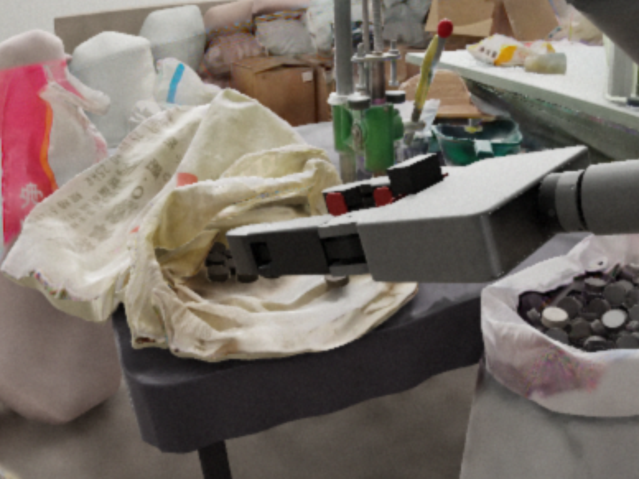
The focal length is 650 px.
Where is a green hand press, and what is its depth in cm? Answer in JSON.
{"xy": [359, 134], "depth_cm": 95.9}
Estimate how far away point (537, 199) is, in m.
0.425
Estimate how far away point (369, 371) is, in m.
0.810
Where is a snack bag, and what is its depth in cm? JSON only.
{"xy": [503, 56], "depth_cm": 144.5}
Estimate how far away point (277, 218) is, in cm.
109.3
